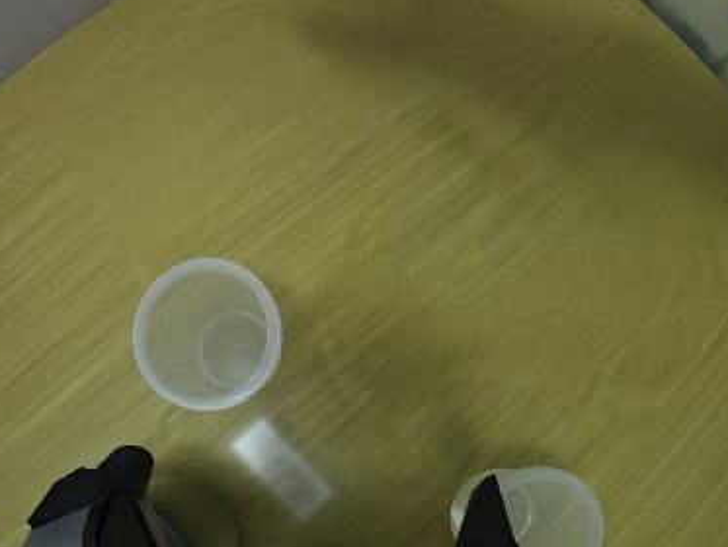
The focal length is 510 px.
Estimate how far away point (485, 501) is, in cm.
10.9
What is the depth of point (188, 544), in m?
0.15
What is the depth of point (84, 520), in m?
0.08
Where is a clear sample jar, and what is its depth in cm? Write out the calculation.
Pixel: (203, 360)
Edge pixels: (207, 257), (207, 409)
Apparent size = 409 - 257 = 152 px
Actual size ≈ 5.6 cm
Distance from the camera = focal length × actual size / apparent size = 510 × 5.6 / 152 = 18.8 cm
